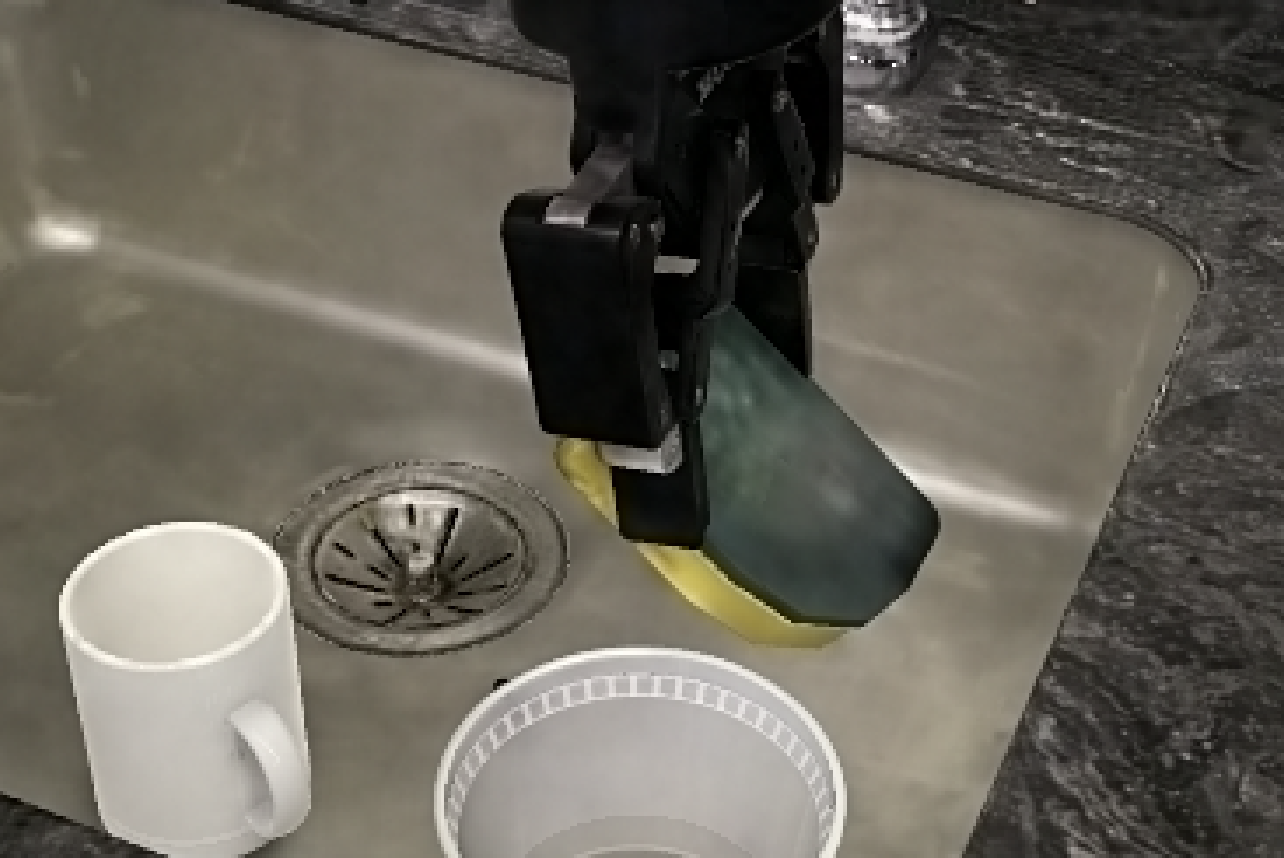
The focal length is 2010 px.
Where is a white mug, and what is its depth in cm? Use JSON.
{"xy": [141, 639], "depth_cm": 65.5}
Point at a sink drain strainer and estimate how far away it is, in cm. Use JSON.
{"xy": [400, 541], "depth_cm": 80.6}
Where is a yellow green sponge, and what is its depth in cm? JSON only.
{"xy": [809, 527], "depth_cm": 50.2}
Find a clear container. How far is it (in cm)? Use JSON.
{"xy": [624, 758], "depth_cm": 63.8}
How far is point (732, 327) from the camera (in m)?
0.520
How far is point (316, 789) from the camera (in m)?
0.671
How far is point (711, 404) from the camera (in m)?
0.501
